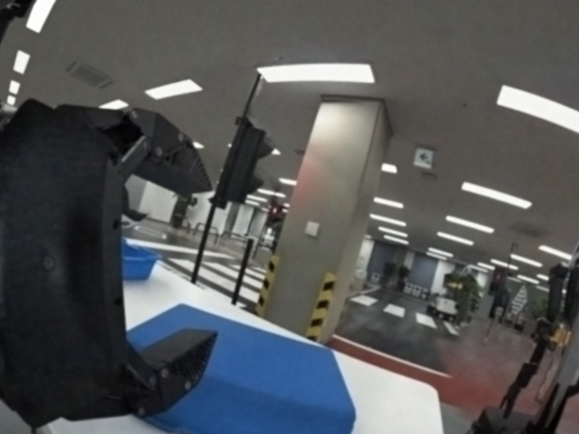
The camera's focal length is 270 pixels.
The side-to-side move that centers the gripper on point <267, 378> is 2.3 cm to the right.
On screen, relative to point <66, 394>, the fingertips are higher.
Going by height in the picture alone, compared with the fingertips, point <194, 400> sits lower.
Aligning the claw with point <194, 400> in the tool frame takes 4.2 cm to the left and 14.3 cm down.
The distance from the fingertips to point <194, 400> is 15.4 cm.
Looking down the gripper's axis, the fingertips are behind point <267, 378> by 8.1 cm.
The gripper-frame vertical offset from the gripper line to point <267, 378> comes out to 12.8 cm down.
